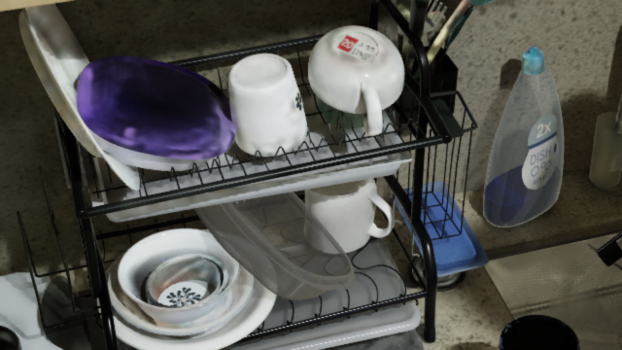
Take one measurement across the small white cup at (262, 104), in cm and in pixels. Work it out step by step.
True size ≈ 8.1 cm
Edges: (230, 111), (301, 98)
Size in pixels = √((301 - 230)² + (111 - 98)²) = 72 px
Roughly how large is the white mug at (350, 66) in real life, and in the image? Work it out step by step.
True size ≈ 11.1 cm
Edges: (317, 41), (395, 100)
Size in pixels = √((395 - 317)² + (100 - 41)²) = 98 px
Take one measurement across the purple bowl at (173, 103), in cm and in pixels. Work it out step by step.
True size ≈ 17.9 cm
Edges: (76, 92), (234, 123)
Size in pixels = √((234 - 76)² + (123 - 92)²) = 161 px
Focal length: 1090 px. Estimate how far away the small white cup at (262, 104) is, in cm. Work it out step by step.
Depth = focal length · true size / size in pixels = 1090 · 8.1 / 72 = 122.6 cm
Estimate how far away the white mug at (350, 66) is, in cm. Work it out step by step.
Depth = focal length · true size / size in pixels = 1090 · 11.1 / 98 = 123.5 cm
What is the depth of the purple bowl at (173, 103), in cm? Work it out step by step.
Depth = focal length · true size / size in pixels = 1090 · 17.9 / 161 = 121.2 cm
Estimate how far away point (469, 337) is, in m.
1.427
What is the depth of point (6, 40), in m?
1.300
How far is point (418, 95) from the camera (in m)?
1.273
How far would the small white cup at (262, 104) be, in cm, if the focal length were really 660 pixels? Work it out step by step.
Depth = focal length · true size / size in pixels = 660 · 8.1 / 72 = 74.2 cm
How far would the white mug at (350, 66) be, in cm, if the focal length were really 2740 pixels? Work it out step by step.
Depth = focal length · true size / size in pixels = 2740 · 11.1 / 98 = 310.3 cm
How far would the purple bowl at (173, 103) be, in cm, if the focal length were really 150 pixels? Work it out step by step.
Depth = focal length · true size / size in pixels = 150 · 17.9 / 161 = 16.7 cm
